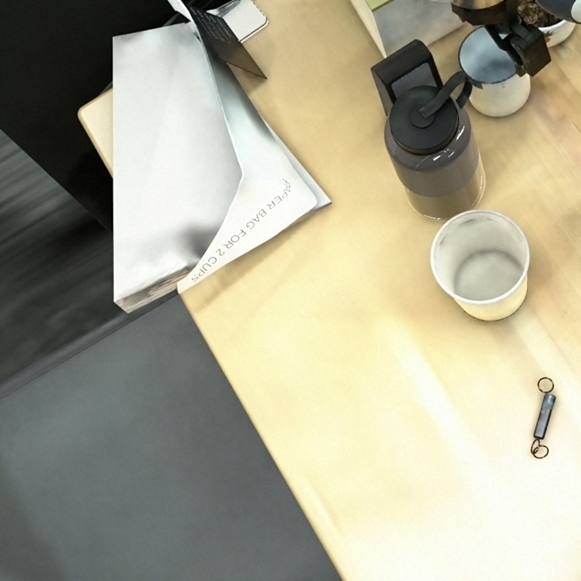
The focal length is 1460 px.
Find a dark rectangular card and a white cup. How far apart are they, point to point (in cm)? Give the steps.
Dark rectangular card: pixel (213, 26), depth ≈ 169.4 cm
White cup: pixel (481, 241), depth ≈ 159.1 cm
Difference in the image plane ≈ 39.3 cm
Depth difference = 169.4 - 159.1 = 10.3 cm
Total distance = √(difference in the image plane² + depth difference²) = √(39.3² + 10.3²) = 40.6 cm
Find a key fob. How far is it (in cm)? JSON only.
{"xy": [546, 411], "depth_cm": 155.2}
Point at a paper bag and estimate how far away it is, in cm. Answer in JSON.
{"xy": [283, 193], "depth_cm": 162.1}
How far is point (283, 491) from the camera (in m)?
2.61
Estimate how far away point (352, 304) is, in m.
1.64
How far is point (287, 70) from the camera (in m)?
1.73
